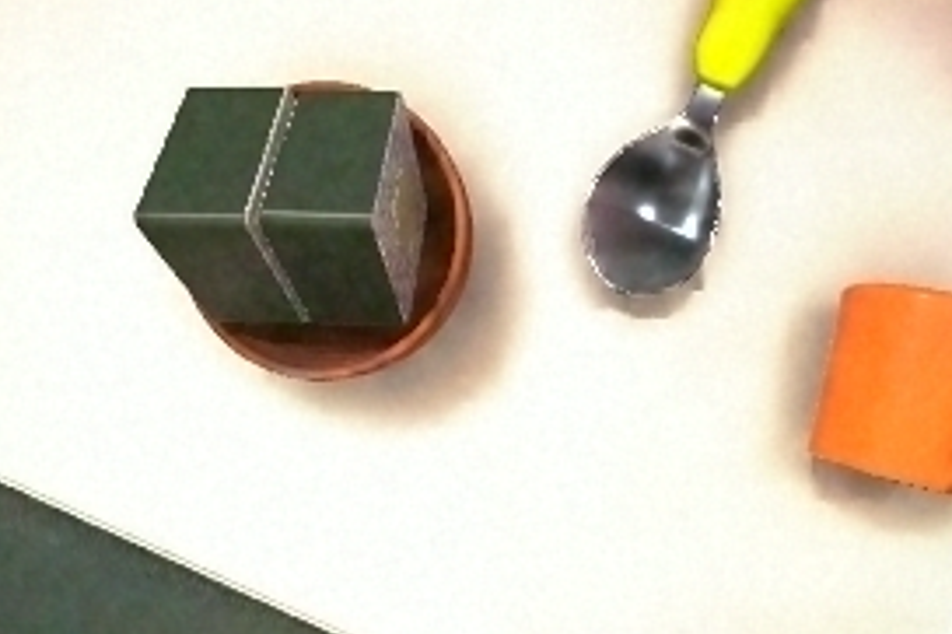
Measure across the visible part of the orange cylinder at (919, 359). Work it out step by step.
True span ≈ 3.8 cm
Edges: (890, 479), (937, 291)
Apparent span = √((937 - 890)² + (479 - 291)²) = 194 px
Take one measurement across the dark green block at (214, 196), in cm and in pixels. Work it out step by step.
True span ≈ 4.8 cm
Edges: (208, 87), (223, 322)
Apparent span = √((223 - 208)² + (322 - 87)²) = 235 px
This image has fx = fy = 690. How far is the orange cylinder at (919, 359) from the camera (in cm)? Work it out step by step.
Depth = focal length · true span / apparent span = 690 · 3.8 / 194 = 13.5 cm
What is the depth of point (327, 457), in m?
0.181
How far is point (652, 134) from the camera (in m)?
0.167
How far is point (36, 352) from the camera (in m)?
0.189
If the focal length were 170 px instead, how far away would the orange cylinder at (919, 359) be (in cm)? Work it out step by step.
Depth = focal length · true span / apparent span = 170 · 3.8 / 194 = 3.3 cm
